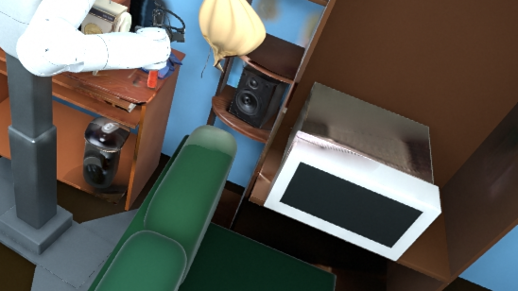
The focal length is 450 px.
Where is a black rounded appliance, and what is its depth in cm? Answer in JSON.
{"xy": [107, 142], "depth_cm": 184.0}
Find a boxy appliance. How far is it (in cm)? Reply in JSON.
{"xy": [373, 157], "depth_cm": 160.6}
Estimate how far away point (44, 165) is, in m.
1.628
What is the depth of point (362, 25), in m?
1.748
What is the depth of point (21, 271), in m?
1.828
